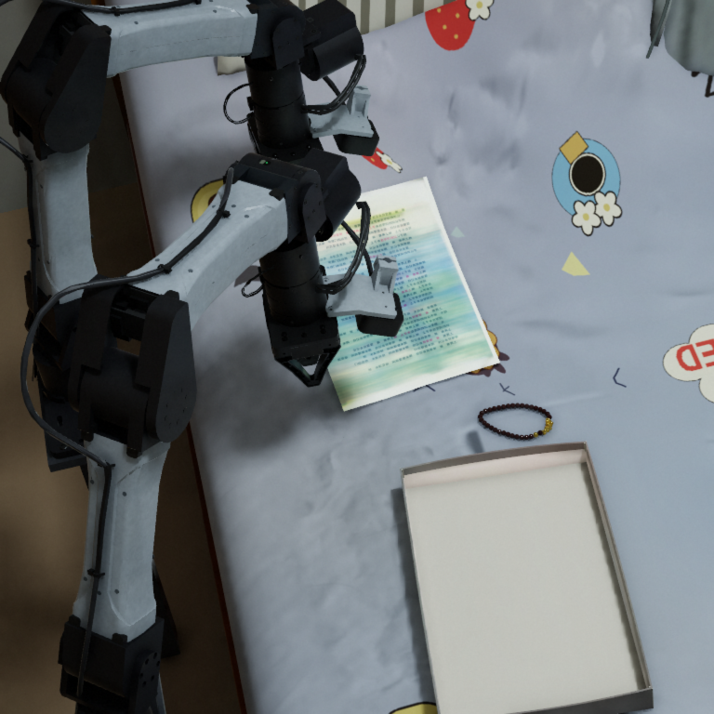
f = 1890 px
<question>does the camera sit more than 4 meters from the dark red bead bracelet at (548, 423)
(yes/no)</question>
<answer>No.</answer>
<question>Quick one: pixel (199, 622) or the shallow open box at (532, 550), which is farther out from the camera? Tell me briefly.</question>
<answer>That would be pixel (199, 622).</answer>
<question>Tell me how far into the scene pixel (75, 418) sits, measured from the camera. Tell me briefly.</question>
<answer>About 2.06 meters from the camera.</answer>
